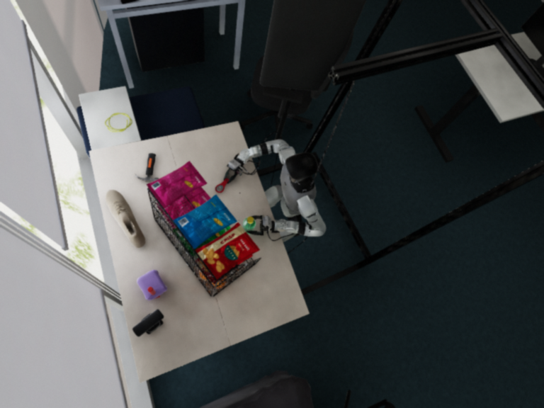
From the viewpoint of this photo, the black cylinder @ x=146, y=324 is 1.55m away.
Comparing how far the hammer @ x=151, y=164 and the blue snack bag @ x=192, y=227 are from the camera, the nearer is the blue snack bag.
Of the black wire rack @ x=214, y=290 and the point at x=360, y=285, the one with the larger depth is the point at x=360, y=285.
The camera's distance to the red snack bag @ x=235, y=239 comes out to 1.48m.
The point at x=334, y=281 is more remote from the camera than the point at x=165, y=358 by 1.07m.
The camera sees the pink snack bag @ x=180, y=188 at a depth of 1.52m.
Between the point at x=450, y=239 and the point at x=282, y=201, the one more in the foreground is the point at x=282, y=201.
